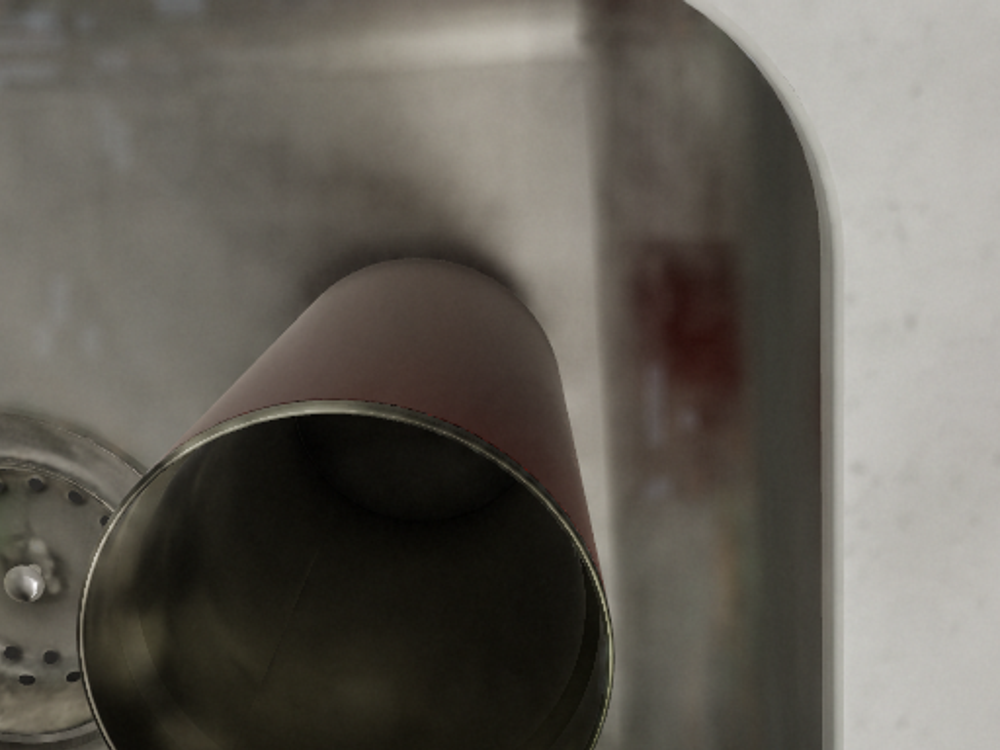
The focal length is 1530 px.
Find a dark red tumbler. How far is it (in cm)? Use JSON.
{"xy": [444, 489], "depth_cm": 38.0}
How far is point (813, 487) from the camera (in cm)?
30.0
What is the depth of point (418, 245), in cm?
36.8
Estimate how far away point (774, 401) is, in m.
0.341
